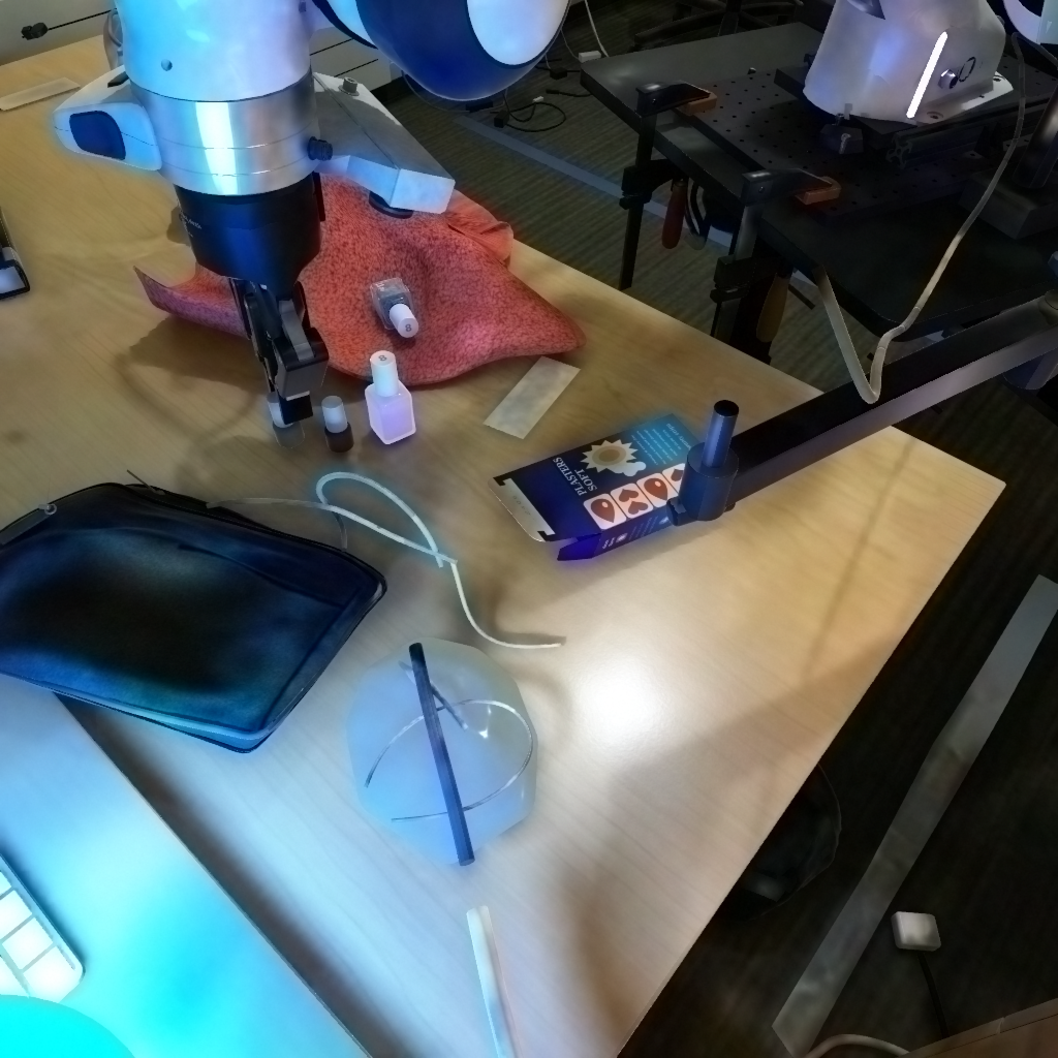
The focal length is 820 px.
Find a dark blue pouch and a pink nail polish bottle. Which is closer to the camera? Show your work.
Dark blue pouch: pixel (90, 608), depth ≈ 45.7 cm
Pink nail polish bottle: pixel (385, 415), depth ≈ 59.1 cm
Comparison: 45.7 < 59.1
Closer: dark blue pouch
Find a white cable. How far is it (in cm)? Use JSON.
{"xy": [330, 508], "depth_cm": 52.2}
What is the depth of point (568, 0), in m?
0.374
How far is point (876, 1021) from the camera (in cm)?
102.9
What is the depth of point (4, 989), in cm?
36.5
